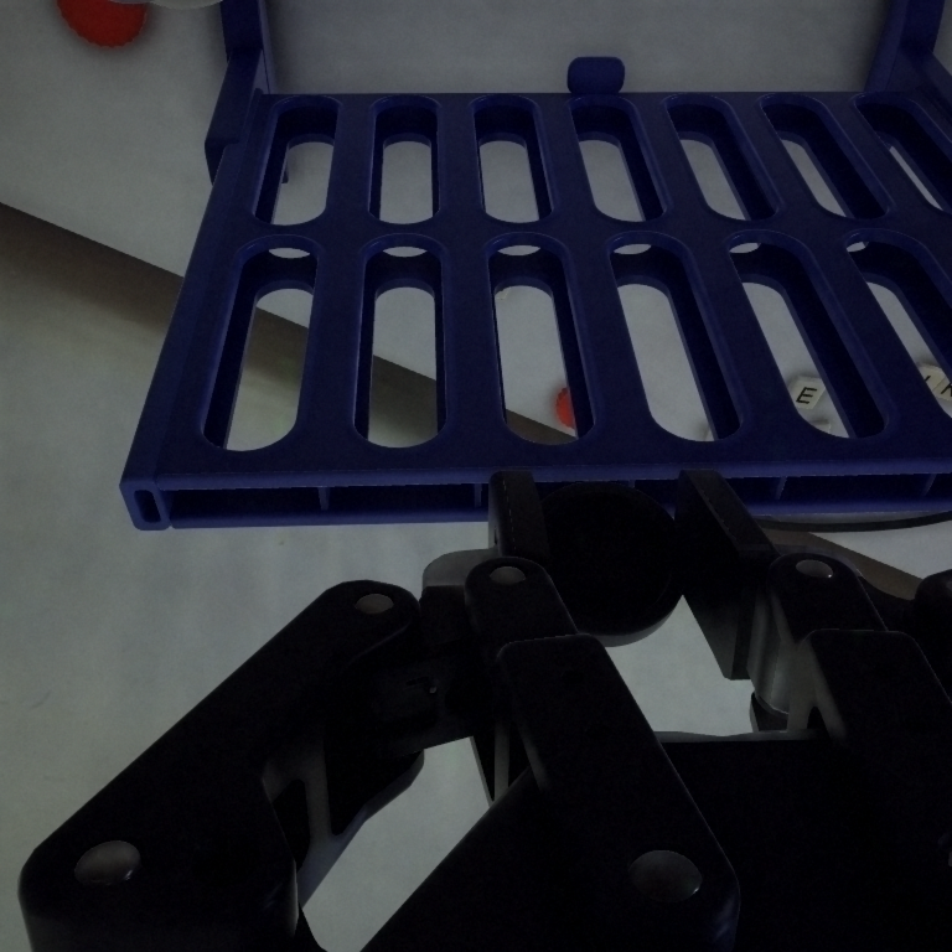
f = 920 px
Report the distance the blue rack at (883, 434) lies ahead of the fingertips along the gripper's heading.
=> 0.038m
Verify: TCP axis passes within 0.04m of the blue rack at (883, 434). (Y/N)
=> N
